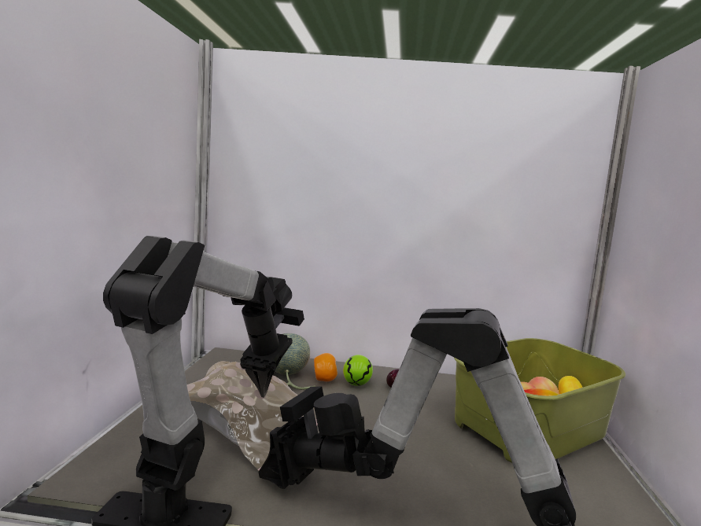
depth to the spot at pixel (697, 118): 87.3 centimetres
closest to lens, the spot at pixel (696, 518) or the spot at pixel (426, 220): The spot at pixel (696, 518)
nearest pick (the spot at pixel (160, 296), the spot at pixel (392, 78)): The spot at pixel (160, 296)
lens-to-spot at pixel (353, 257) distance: 133.7 centimetres
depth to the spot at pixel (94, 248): 94.1 centimetres
